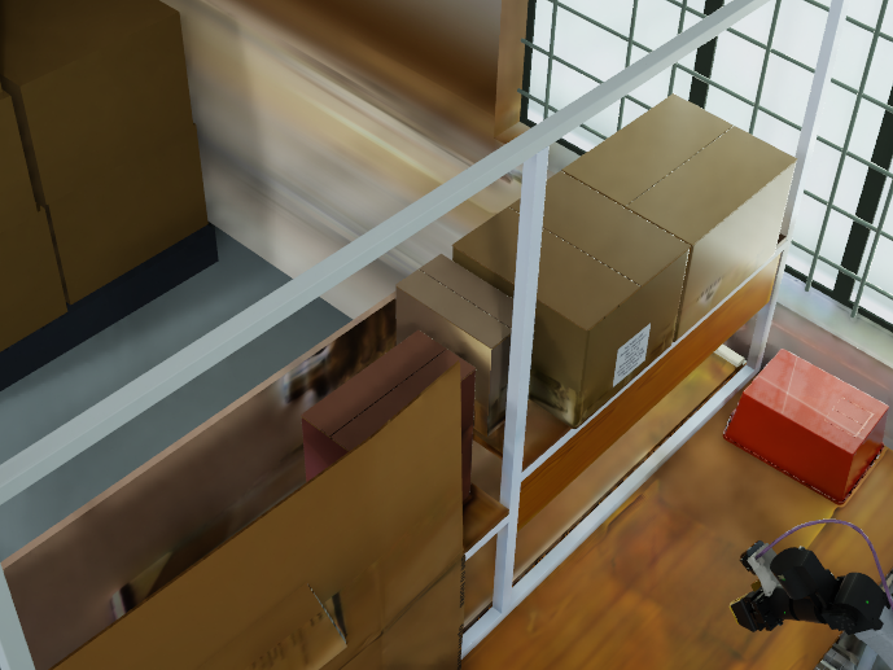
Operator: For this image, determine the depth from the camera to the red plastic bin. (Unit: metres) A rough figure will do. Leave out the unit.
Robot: 2.9
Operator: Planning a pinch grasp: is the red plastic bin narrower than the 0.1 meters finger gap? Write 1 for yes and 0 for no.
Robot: 0
